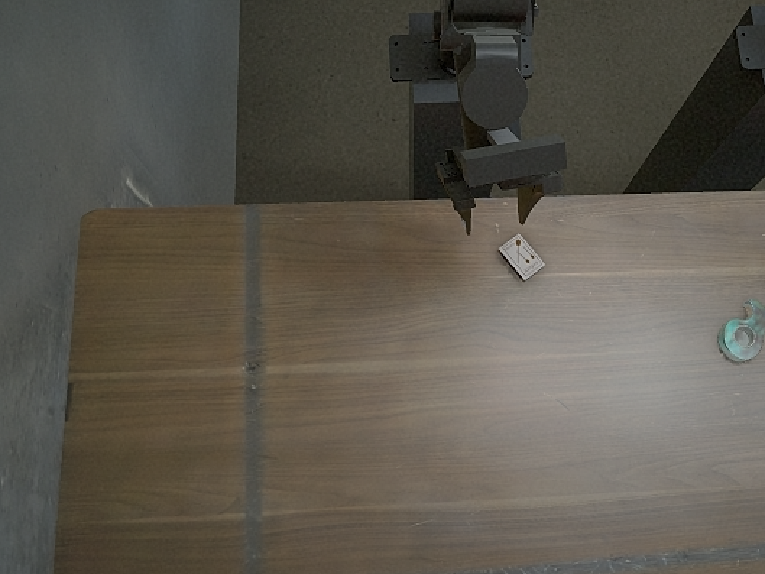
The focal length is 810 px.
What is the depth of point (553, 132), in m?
2.07
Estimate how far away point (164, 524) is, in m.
0.95
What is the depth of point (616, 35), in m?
2.15
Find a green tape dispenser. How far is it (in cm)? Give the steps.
Location: (748, 343)
Edge pixels: (732, 319), (761, 347)
Size in the image = √((761 - 732)² + (347 - 319)²) = 40 px
Actual size ≈ 5.0 cm
Distance = focal length · actual size / size in the image = 810 · 5.0 / 40 = 101.2 cm
